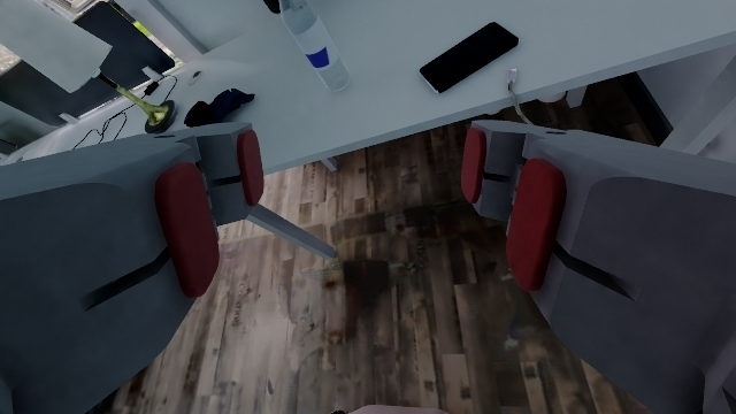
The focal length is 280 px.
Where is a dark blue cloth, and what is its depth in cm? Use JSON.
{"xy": [202, 112], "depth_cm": 71.7}
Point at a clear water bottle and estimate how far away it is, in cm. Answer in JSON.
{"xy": [324, 63], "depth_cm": 56.2}
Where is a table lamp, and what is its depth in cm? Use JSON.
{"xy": [60, 47], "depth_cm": 65.4}
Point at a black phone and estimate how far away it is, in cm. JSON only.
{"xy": [462, 67], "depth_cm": 50.4}
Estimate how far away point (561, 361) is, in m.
0.867
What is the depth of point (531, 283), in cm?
6.5
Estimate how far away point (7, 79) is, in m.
1.075
